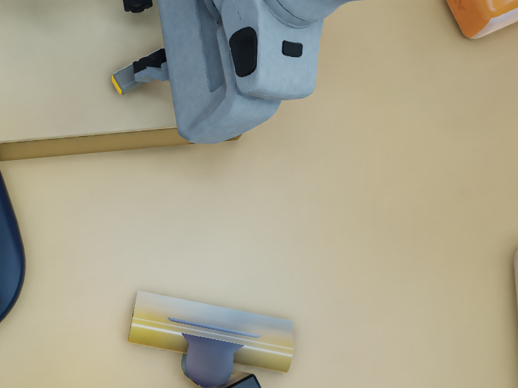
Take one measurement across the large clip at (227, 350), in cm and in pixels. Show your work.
True size: about 14.7 cm
Opposite edges: (129, 331), (291, 363)
Size in pixels = sqrt((291 - 129)^2 + (363 - 331)^2) = 165 px
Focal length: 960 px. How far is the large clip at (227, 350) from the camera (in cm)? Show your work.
Depth = focal length * true size / size in pixels = 960 * 14.7 / 165 = 85.5 cm
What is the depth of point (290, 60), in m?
0.65
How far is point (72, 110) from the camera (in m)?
0.80
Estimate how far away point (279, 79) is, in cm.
64.8
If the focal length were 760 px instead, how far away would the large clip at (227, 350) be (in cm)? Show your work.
Depth = focal length * true size / size in pixels = 760 * 14.7 / 165 = 67.7 cm
